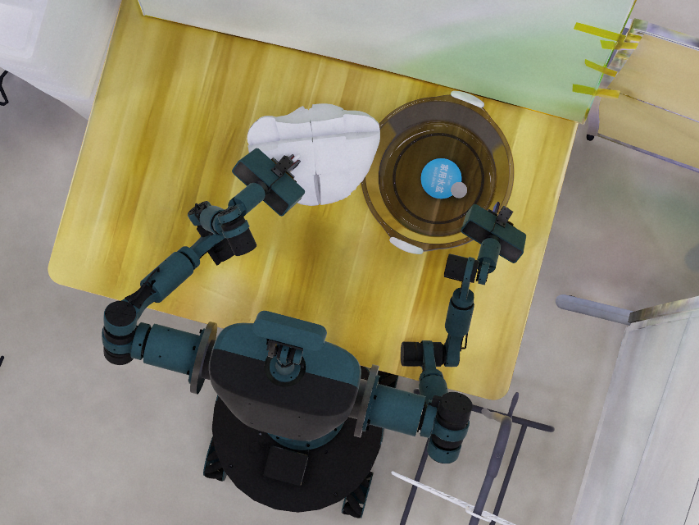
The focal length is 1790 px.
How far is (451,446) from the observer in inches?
157.45

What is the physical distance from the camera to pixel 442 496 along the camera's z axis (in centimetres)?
383.0

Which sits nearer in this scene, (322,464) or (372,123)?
(372,123)

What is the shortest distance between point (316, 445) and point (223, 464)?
10.44 inches

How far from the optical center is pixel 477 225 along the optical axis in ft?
13.79

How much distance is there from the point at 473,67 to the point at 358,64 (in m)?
0.35

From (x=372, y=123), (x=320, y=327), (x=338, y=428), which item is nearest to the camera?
(x=320, y=327)

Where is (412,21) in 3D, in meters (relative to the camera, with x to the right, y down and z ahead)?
(0.145, -0.552, 4.098)

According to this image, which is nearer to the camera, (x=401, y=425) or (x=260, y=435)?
(x=401, y=425)

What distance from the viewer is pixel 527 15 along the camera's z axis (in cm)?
384.6

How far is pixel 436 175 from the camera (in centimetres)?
448.3

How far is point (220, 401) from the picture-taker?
194.95 inches

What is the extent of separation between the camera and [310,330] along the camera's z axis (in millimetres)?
3786

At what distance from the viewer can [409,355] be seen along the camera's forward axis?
4.27 meters

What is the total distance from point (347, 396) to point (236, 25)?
3.500ft

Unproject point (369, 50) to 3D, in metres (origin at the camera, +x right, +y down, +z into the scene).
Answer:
(0.050, -0.520, 4.383)

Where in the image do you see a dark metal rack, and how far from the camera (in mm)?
[497,456], 3705 mm

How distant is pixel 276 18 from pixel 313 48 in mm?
190
